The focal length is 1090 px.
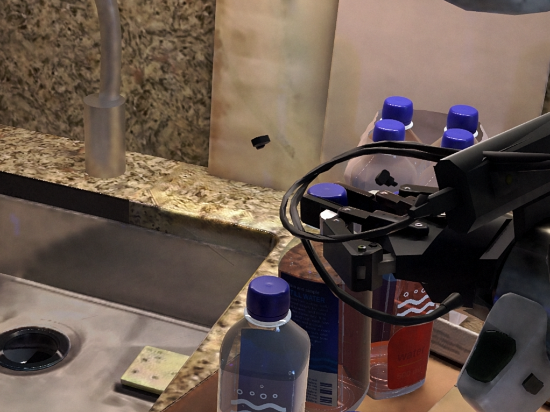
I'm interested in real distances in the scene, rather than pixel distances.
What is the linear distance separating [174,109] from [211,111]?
61mm

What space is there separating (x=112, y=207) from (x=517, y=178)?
28.09 inches

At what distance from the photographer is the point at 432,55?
3.728 ft

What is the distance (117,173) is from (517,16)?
0.497 m

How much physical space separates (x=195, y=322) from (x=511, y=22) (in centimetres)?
49.4

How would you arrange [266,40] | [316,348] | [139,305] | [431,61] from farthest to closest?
[139,305] > [266,40] > [431,61] > [316,348]

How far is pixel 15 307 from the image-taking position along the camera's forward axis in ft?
4.227

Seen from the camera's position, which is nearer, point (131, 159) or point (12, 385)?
point (12, 385)

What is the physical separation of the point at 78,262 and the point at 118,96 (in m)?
0.205

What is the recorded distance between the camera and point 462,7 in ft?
1.362

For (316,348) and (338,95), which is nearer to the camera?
(316,348)

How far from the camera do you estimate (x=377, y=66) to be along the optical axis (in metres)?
1.159

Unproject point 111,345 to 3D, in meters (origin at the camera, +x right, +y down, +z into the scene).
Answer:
(-0.185, 0.157, 1.232)

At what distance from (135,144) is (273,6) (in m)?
0.273

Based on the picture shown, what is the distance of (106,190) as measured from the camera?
126.3 cm

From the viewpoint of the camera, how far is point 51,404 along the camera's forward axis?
3.720 ft

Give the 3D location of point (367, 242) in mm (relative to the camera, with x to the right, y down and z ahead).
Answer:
(59, 23, 701)

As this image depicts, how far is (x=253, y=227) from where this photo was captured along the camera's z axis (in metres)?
1.203

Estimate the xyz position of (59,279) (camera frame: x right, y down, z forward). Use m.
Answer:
(-0.261, 0.090, 1.325)

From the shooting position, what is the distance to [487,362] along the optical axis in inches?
24.82

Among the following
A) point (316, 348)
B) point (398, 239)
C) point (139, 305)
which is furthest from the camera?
point (139, 305)

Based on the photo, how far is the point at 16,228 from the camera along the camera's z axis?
1.314m
